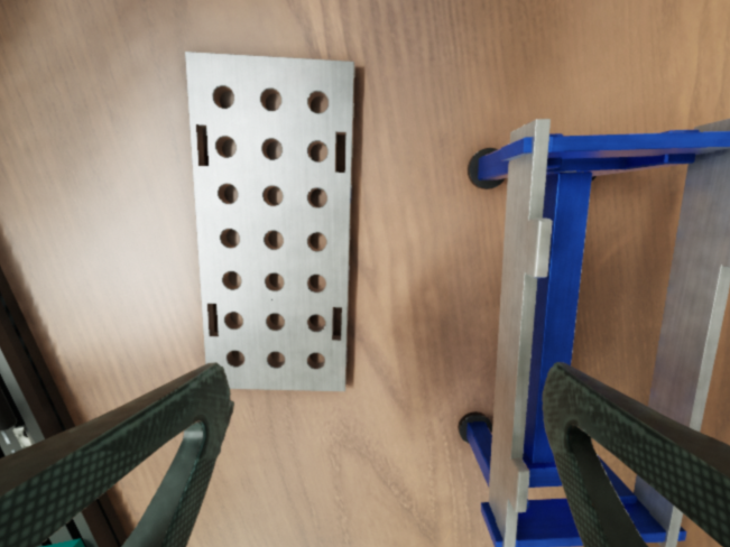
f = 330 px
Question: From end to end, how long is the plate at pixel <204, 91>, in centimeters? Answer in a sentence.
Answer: Along its longest axis, the plate at pixel <204, 91> measures 18.4 centimeters.

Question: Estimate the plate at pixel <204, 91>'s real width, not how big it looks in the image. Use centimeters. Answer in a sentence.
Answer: Measured across, the plate at pixel <204, 91> comes to 8.4 centimeters.

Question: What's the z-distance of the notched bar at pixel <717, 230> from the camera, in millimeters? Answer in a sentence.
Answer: The z-distance from the camera to the notched bar at pixel <717, 230> is 123 millimeters.

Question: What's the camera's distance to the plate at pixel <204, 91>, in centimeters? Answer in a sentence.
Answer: From the lens, the plate at pixel <204, 91> is about 17.0 centimeters away.

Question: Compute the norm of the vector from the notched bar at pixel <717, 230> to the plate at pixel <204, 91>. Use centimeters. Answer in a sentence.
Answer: From the notched bar at pixel <717, 230> to the plate at pixel <204, 91> it is 23.0 centimeters.

